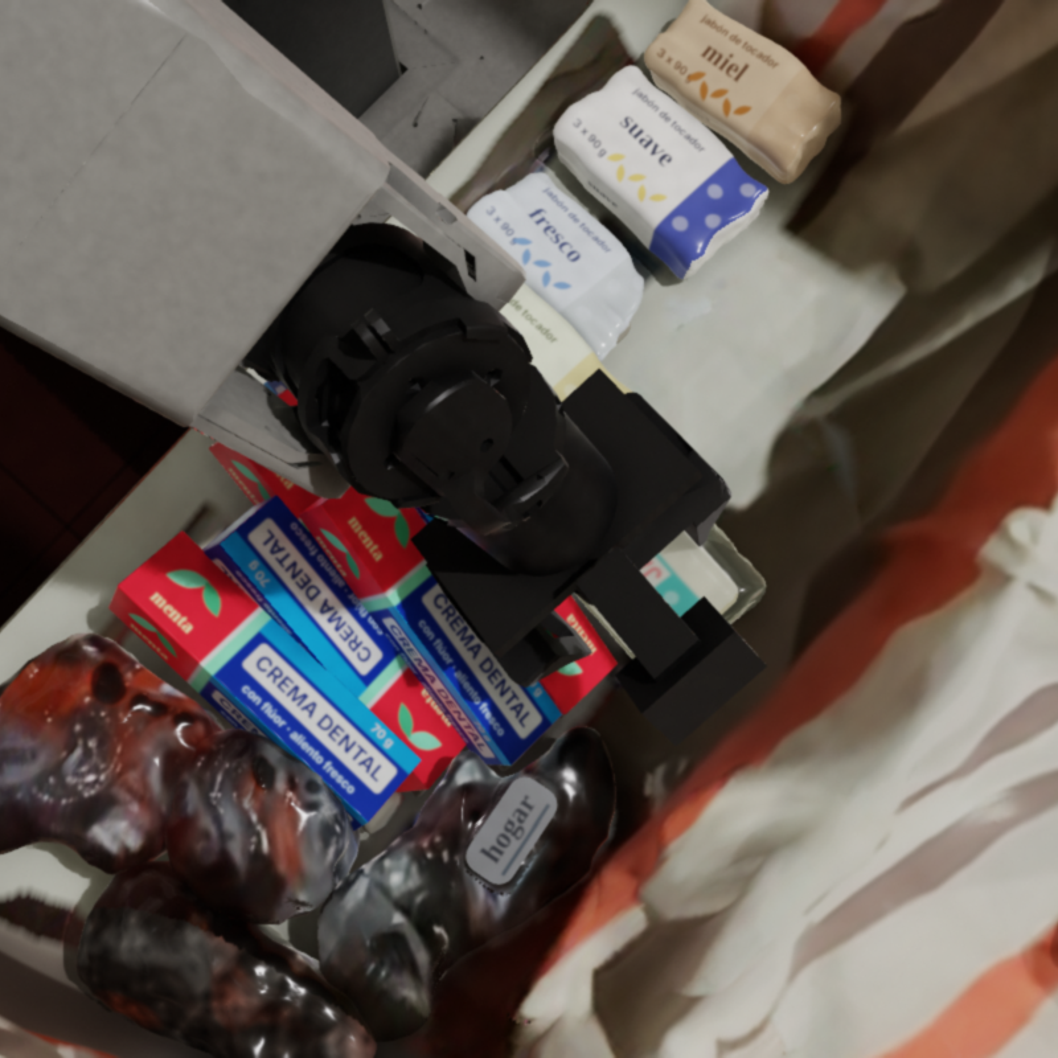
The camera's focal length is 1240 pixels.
- the soap pack at (664, 187) longest visible dimension: 97 mm
- width (the soap pack at (664, 187)): 59 mm
- the beige soap pack at (779, 113) z distance from camera: 572 mm
